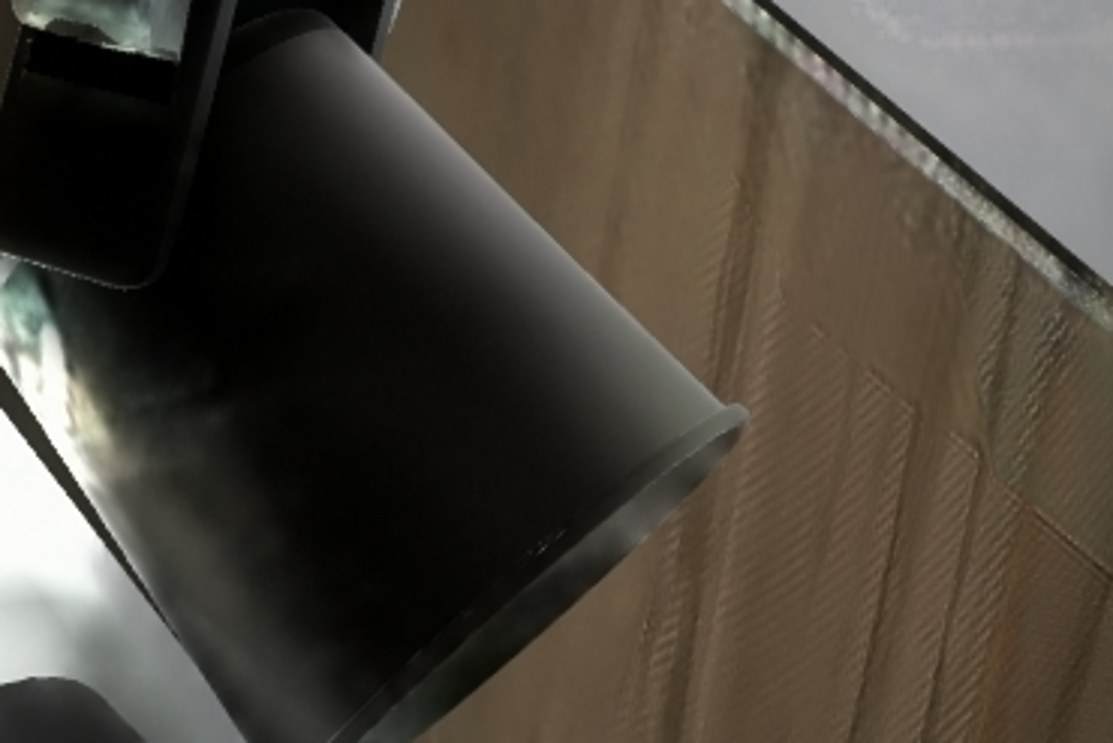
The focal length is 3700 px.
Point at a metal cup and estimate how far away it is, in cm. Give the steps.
Pixel: (410, 329)
Edges: (129, 565), (523, 210)
Size in pixels = √((523 - 129)² + (565 - 210)²) = 530 px
Real size ≈ 6.1 cm
Distance from the camera = focal length · real size / size in pixels = 3700 · 6.1 / 530 = 42.6 cm
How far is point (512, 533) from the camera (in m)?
0.401
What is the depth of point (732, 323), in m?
1.045
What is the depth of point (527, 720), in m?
1.180
